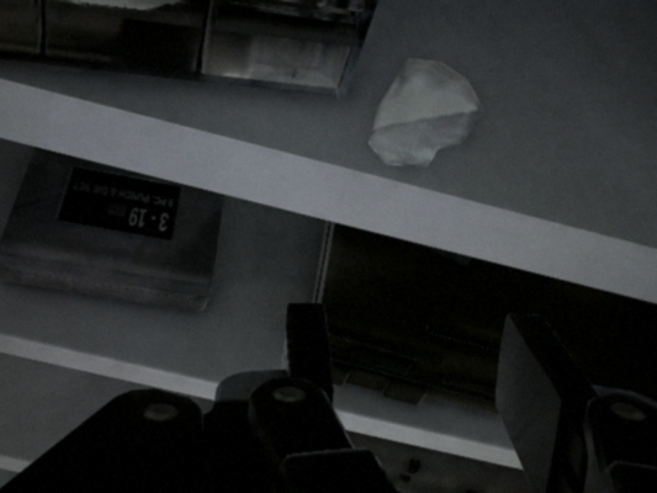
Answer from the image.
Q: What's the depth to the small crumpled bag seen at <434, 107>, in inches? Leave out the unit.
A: 17
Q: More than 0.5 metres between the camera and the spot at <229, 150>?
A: No
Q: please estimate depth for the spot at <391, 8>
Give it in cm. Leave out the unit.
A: 48
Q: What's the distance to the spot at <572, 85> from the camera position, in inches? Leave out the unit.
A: 19
